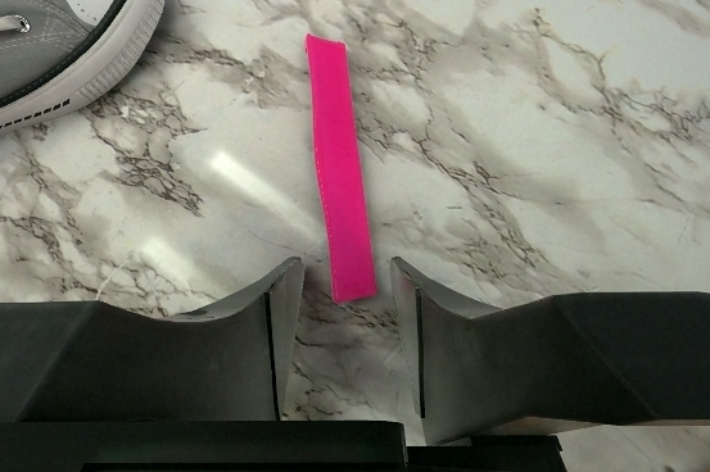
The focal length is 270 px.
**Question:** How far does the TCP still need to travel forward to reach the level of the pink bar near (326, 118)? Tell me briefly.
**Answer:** Around 71mm forward.

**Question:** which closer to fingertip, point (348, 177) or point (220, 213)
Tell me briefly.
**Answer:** That's point (348, 177).

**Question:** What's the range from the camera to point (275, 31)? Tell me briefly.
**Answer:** I'd estimate 187mm.

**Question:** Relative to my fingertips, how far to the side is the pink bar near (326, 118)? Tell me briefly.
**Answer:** Looks like 10mm to the left.

